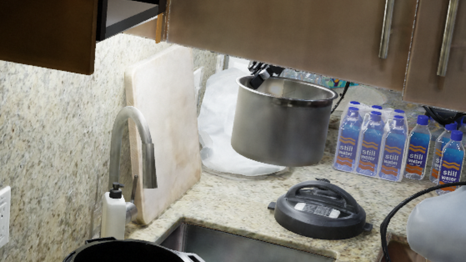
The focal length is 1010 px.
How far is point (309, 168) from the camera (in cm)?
286.0
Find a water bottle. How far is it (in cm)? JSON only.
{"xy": [455, 166], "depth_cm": 272.0}
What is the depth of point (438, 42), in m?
1.432
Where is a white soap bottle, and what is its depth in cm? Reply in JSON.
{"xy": [108, 223], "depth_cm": 204.4}
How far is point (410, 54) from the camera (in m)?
1.449
